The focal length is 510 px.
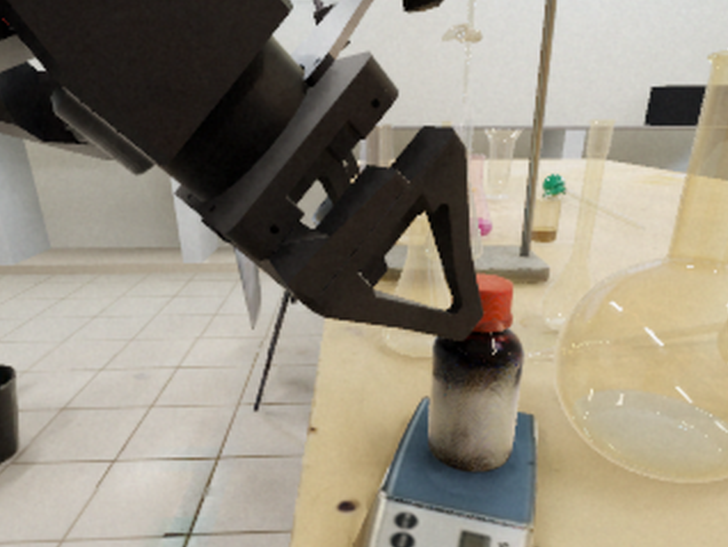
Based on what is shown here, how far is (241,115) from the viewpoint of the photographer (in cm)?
15.6

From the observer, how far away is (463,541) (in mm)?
210

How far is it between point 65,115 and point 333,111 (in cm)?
7.6

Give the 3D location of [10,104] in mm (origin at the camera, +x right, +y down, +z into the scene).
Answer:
(-376, -174, 583)

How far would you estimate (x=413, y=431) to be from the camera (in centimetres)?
29.0

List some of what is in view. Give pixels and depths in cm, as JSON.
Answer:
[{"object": "grey retort stand", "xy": [523, 262], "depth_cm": 64.8}, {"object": "bottle", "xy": [488, 360], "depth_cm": 23.4}, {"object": "large round glass flask", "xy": [687, 351], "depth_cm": 23.2}, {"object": "empty volumetric flask", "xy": [573, 275], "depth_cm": 46.1}]

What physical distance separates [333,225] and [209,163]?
43 millimetres

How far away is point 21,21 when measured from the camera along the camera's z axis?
12.2 centimetres

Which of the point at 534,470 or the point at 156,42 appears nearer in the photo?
the point at 156,42

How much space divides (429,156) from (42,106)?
0.685 metres

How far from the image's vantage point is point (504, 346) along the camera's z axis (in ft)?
0.782

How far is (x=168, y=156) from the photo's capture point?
0.461 feet

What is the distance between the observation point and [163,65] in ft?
0.445

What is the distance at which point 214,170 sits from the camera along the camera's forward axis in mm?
162

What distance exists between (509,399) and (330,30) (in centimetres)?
17.6

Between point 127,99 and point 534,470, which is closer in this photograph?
point 127,99

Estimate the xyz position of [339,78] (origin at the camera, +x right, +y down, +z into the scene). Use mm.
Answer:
(-6, -53, 153)
